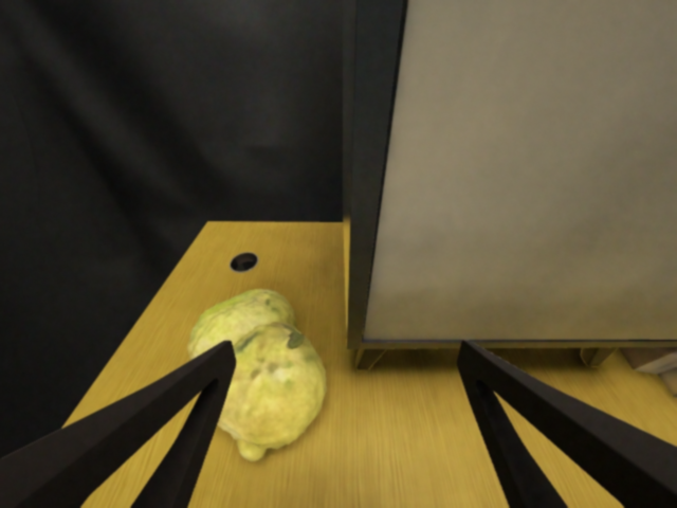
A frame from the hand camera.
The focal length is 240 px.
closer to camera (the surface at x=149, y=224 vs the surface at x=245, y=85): surface at x=245, y=85
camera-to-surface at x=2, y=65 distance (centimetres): 46.0
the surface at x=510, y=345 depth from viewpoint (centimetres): 26.1
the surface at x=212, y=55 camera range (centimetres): 54.1
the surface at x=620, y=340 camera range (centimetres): 25.6
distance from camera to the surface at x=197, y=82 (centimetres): 56.9
